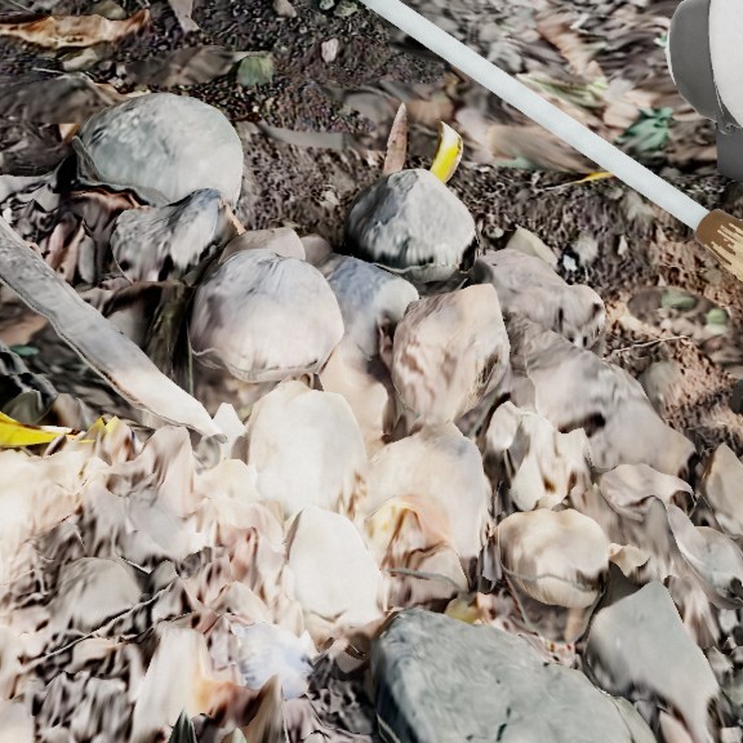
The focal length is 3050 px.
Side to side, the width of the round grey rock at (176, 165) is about 0.11 m.
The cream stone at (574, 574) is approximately 0.10 m in width.
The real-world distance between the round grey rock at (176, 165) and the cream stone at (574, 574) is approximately 0.63 m.
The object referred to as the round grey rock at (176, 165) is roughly 0.19 m long.
